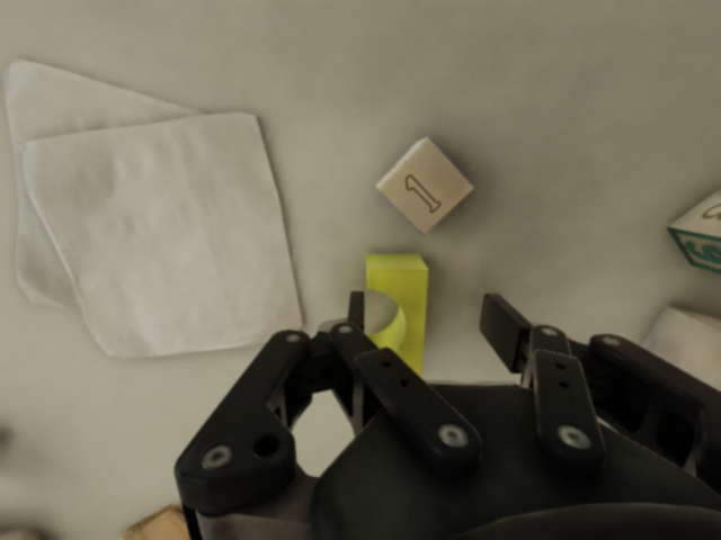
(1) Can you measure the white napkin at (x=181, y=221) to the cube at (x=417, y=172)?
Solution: 12.3 centimetres
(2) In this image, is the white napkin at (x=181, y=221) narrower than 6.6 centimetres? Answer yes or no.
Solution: No
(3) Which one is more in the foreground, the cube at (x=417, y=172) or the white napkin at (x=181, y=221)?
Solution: The cube
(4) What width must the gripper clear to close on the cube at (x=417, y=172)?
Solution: 3.0 centimetres
